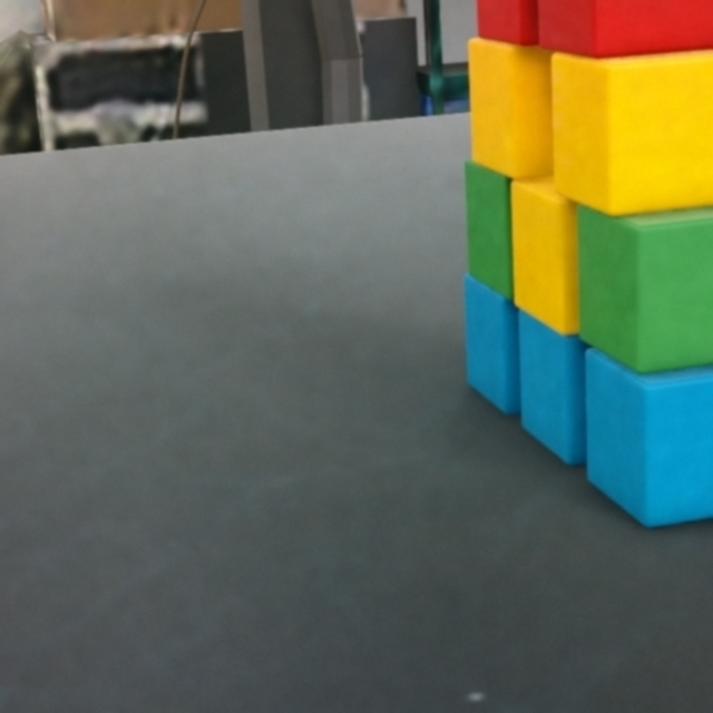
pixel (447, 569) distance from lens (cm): 30
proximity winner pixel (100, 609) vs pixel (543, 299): pixel (100, 609)
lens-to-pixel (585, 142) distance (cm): 32
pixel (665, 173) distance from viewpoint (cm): 31
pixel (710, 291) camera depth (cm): 31
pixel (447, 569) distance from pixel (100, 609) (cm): 6
